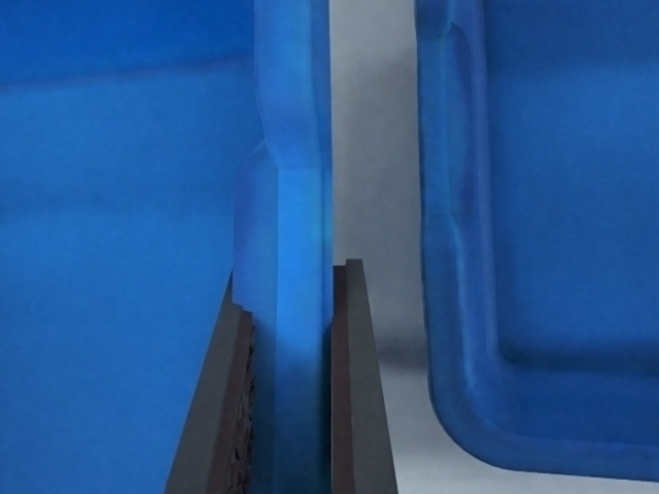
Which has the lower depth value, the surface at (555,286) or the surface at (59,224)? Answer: the surface at (59,224)
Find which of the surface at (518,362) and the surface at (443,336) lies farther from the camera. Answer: The surface at (518,362) is farther.
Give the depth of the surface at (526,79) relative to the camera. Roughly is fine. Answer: Roughly 28 centimetres from the viewpoint.
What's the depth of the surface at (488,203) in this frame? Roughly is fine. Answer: 26 centimetres, roughly.
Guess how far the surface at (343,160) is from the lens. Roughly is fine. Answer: 29 centimetres, roughly.
